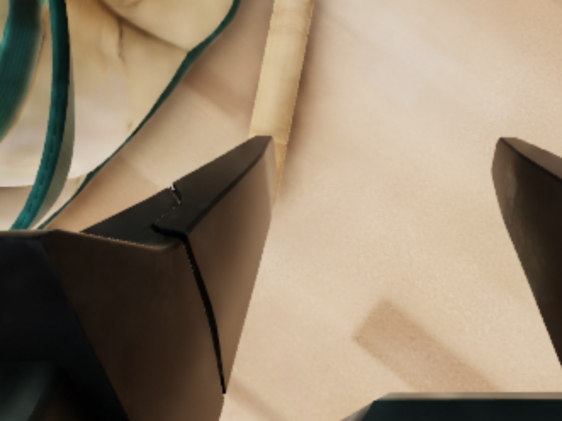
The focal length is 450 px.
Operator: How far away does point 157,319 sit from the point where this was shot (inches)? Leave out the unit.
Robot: 2.3
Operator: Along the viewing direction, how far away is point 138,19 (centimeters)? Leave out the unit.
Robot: 15.1
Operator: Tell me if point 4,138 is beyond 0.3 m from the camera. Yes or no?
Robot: No
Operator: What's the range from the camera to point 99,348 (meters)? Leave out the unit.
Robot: 0.049
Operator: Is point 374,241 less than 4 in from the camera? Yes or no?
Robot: No
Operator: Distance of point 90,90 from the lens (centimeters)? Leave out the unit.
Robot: 14.7
